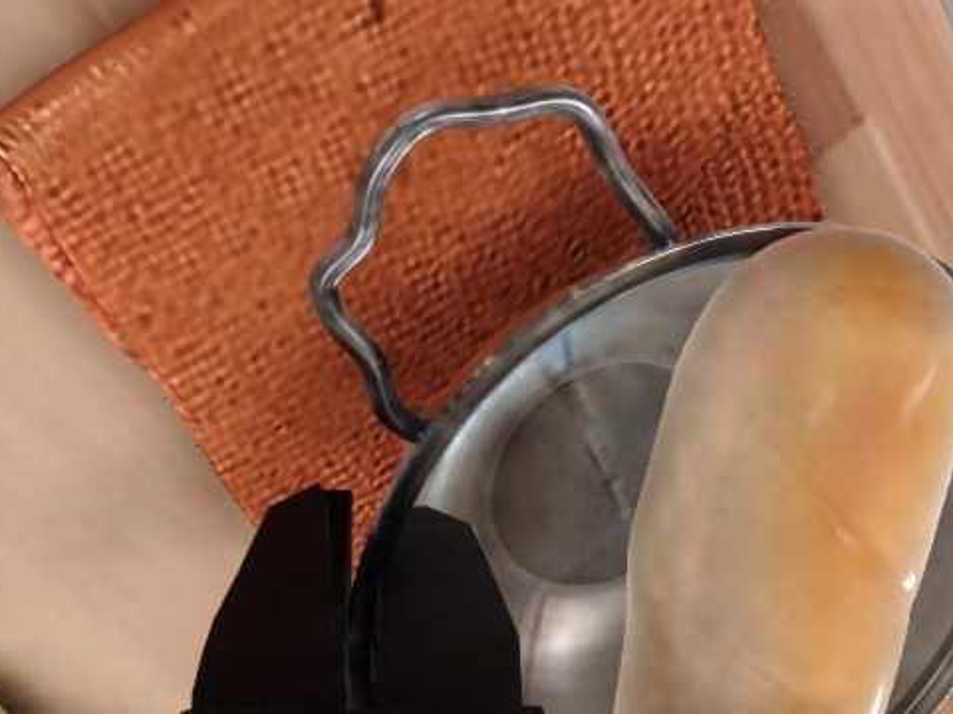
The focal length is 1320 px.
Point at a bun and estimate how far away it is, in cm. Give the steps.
Location: (842, 367)
Edge pixels: (653, 446), (936, 523)
Size in pixels = √((936 - 653)² + (523 - 446)²) = 293 px
Actual size ≈ 3.0 cm
Distance from the camera = focal length · actual size / size in pixels = 1320 · 3.0 / 293 = 13.5 cm
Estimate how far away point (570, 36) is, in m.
0.187
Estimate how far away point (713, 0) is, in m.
0.193
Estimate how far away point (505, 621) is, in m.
0.138
